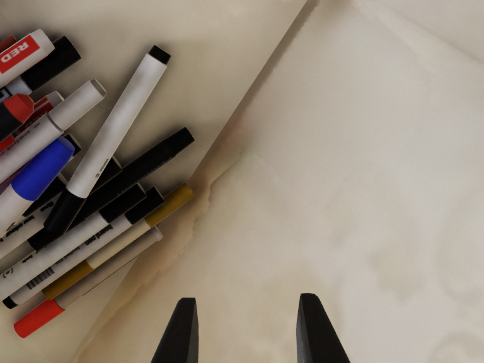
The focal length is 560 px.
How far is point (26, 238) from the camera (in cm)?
37.8
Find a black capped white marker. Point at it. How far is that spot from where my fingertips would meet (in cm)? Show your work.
Where the fingertips would meet: at (247, 312), depth ~ 11.8 cm
Black capped white marker: at (149, 76), depth ~ 34.8 cm
Forward = object depth - fingertip depth = 34.8 - 11.8 = 23.0 cm
Right of the fingertips ~ -5.9 cm
Down from the fingertips ~ -9.3 cm
Distance = sqrt(forward**2 + right**2 + down**2) = sqrt(23.0**2 + (-5.9)**2 + (-9.3)**2) = 25.5 cm
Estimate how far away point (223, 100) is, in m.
0.41
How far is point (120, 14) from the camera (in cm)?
33.1
